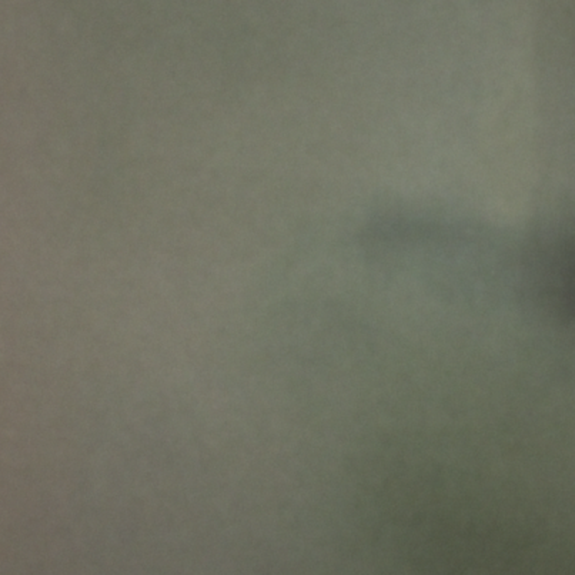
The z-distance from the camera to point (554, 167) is 2.6 inches.
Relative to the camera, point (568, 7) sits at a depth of 2.6 inches.
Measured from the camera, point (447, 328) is 2.5 inches away.
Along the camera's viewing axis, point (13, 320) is 2.6 inches out.
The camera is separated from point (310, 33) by 2.7 inches.
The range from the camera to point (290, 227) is 2.6 inches.
